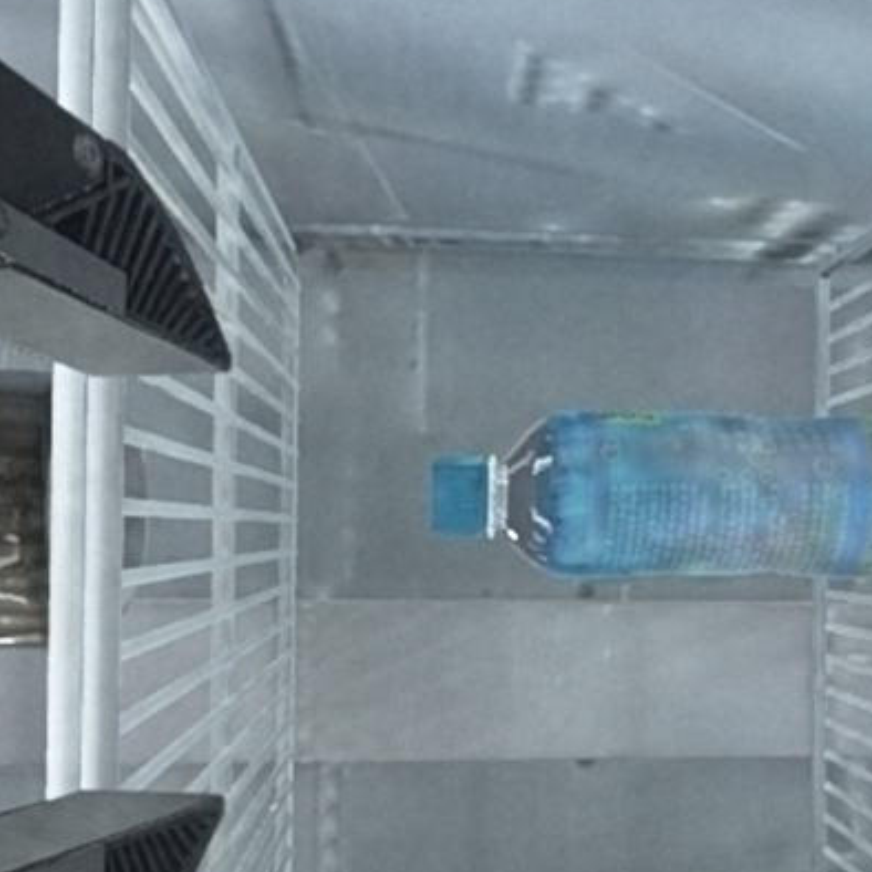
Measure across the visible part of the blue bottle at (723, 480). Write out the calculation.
Actual size ≈ 6.2 cm
Edges: (723, 575), (724, 414)
Apparent size = √((724 - 723)² + (575 - 414)²) = 161 px
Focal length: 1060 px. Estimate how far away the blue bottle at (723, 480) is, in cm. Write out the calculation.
Depth = focal length × actual size / apparent size = 1060 × 6.2 / 161 = 40.8 cm
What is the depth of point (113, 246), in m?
0.146
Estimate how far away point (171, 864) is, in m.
0.164
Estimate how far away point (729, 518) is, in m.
0.394
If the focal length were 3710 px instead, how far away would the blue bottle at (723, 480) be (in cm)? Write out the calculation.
Depth = focal length × actual size / apparent size = 3710 × 6.2 / 161 = 142.9 cm
